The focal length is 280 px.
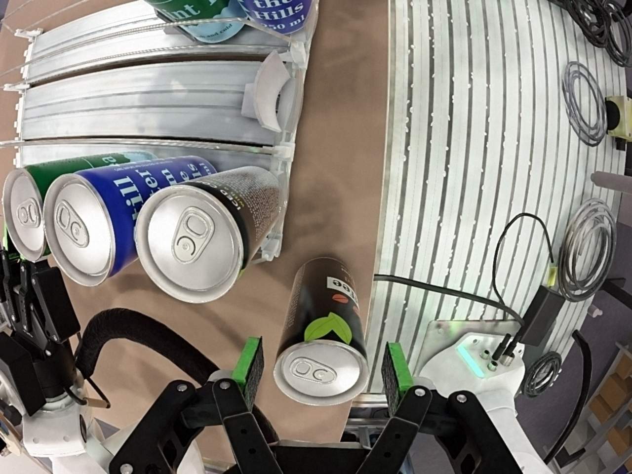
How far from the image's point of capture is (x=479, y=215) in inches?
14.18

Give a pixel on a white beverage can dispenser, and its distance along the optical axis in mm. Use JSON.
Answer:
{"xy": [192, 92], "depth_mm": 197}

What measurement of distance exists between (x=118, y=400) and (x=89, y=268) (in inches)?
17.10

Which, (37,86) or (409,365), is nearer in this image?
(37,86)

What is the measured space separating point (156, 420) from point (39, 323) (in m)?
0.19

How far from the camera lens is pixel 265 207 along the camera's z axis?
15.0 cm

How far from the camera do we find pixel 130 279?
263mm

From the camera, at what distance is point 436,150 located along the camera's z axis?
33.7 centimetres

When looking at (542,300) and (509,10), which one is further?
(542,300)

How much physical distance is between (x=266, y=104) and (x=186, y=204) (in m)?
0.10

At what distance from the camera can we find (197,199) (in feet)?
0.34

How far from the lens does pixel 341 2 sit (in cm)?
17.6

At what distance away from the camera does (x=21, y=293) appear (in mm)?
137

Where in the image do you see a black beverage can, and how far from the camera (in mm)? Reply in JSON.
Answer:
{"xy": [326, 354], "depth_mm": 137}

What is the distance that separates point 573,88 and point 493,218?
0.938 ft

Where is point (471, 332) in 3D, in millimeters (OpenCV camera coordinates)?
(269, 164, 415)

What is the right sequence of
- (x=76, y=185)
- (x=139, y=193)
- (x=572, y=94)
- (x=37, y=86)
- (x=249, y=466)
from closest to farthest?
(x=249, y=466) → (x=76, y=185) → (x=139, y=193) → (x=37, y=86) → (x=572, y=94)

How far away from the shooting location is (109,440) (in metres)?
0.19

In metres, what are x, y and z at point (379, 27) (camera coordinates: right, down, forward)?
(0.052, -0.172, 0.182)
